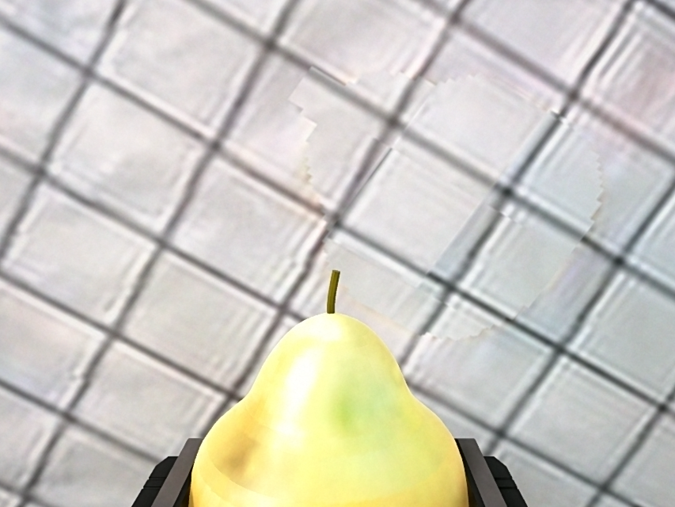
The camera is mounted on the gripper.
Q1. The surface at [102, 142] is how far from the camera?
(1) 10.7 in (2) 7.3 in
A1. (2) 7.3 in

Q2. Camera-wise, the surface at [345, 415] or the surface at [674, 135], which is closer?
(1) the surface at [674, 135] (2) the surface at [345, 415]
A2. (2) the surface at [345, 415]

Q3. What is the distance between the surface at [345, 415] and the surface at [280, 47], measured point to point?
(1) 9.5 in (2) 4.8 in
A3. (2) 4.8 in

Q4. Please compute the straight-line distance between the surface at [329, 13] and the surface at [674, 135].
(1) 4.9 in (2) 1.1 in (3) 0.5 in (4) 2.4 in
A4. (1) 4.9 in

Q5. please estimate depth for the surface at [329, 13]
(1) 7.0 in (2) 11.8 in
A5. (1) 7.0 in

